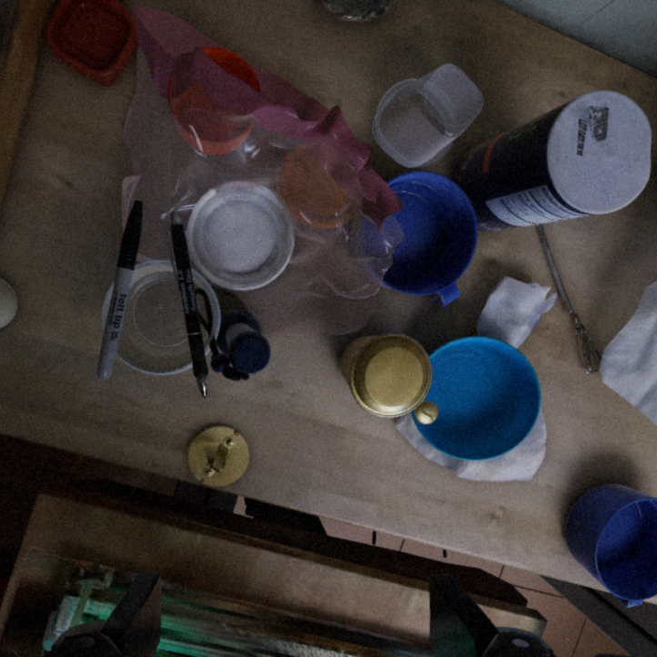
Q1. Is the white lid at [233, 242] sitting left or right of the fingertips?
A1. left

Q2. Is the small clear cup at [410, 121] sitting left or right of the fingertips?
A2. right

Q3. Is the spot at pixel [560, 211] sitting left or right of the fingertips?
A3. right

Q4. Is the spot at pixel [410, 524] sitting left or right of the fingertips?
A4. right

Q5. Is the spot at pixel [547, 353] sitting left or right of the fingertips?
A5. right

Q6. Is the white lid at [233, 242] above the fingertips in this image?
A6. yes

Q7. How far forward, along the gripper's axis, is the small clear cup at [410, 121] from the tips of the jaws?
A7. about 222 millimetres

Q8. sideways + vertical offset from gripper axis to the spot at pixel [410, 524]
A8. 132 millimetres right and 96 millimetres down

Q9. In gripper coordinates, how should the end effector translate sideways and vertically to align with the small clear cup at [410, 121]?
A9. 105 millimetres right and 273 millimetres up

